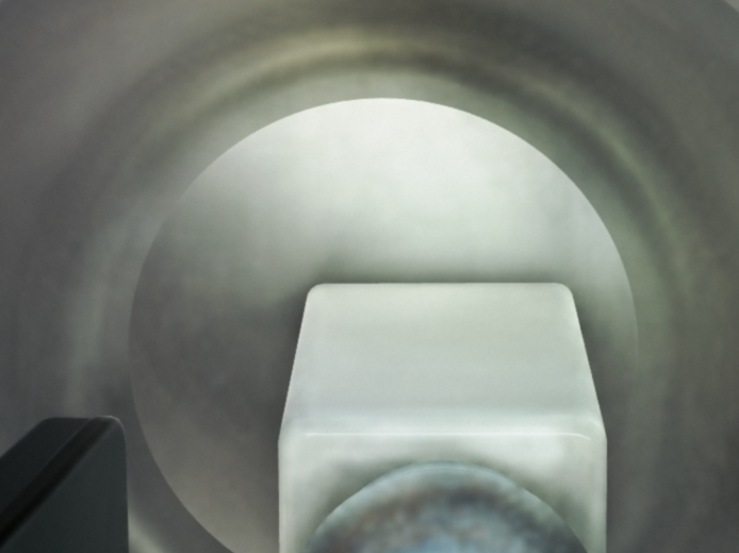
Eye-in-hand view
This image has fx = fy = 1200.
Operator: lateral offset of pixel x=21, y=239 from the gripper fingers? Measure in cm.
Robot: Left 5.2cm.
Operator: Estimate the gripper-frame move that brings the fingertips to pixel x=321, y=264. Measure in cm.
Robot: Left 1.5cm; up 1.5cm; forward 5.6cm.
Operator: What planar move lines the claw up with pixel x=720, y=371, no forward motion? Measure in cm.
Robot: Right 3.8cm; up 0.1cm.
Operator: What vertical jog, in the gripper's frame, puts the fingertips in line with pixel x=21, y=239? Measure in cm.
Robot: Up 1.9cm.
